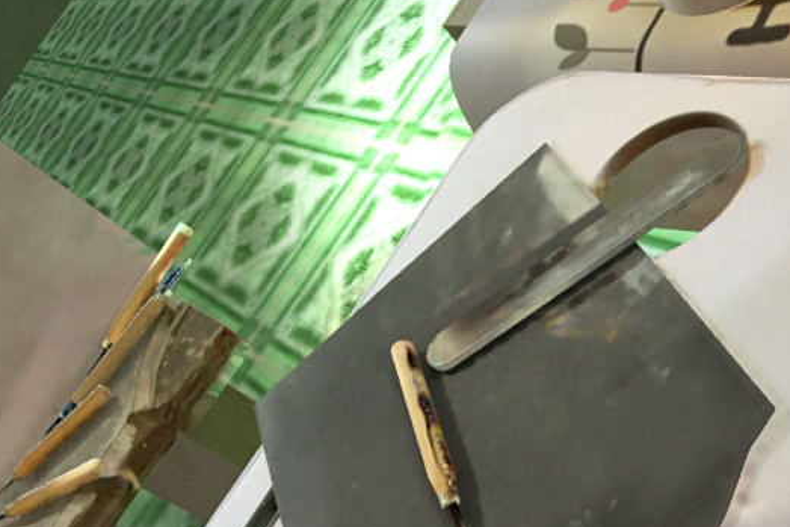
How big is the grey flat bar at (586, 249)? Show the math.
Actual size ≈ 17.7 cm
Opposite edges: (427, 360), (741, 143)
Apparent size = sqrt((741 - 427)^2 + (360 - 143)^2) = 382 px
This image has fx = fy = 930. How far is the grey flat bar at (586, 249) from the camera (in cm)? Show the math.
Distance from the camera = focal length * actual size / apparent size = 930 * 17.7 / 382 = 43.1 cm
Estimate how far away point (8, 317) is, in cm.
67.6
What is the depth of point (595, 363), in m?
0.411
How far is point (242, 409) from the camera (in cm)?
82.2
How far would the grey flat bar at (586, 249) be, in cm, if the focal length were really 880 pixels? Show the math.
Distance from the camera = focal length * actual size / apparent size = 880 * 17.7 / 382 = 40.8 cm
